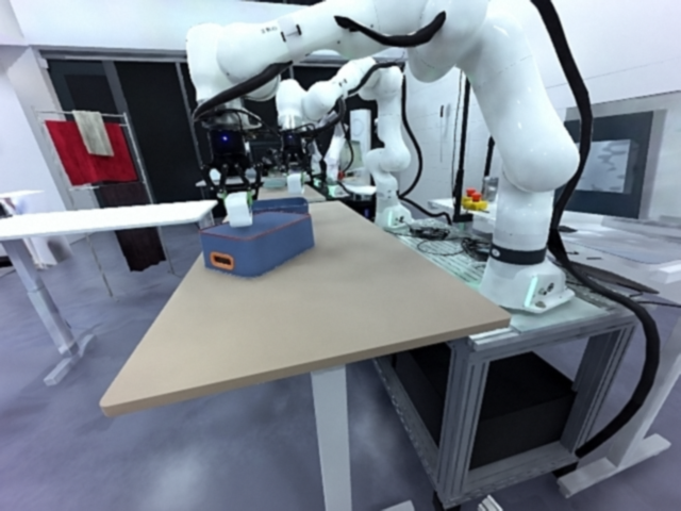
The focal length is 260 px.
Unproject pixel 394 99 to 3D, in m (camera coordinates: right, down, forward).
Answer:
(0.244, -0.707, 1.186)

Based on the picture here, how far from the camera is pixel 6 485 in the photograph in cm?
102.4

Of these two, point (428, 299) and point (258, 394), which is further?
point (258, 394)

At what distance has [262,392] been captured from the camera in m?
1.378

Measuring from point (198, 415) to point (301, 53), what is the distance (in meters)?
1.521

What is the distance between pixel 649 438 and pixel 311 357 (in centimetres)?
152.6

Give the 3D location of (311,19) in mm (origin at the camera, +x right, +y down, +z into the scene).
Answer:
(-50, -405, 450)

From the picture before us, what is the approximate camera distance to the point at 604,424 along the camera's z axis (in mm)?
1153

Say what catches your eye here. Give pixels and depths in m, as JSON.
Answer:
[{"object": "blue basket", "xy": [258, 242], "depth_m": 0.595}, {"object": "white digital clock", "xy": [236, 214], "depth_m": 0.601}]

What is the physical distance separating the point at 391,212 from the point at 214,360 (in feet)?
3.726

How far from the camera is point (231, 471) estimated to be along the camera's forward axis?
1.041 m

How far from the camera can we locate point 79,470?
106.7cm

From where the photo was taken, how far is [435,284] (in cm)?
54.1

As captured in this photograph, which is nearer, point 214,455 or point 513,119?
point 513,119

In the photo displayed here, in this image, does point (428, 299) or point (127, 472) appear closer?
point (428, 299)

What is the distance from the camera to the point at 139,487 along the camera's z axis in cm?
100.3

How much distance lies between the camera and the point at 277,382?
4.695ft

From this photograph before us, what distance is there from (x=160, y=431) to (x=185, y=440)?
0.484 ft
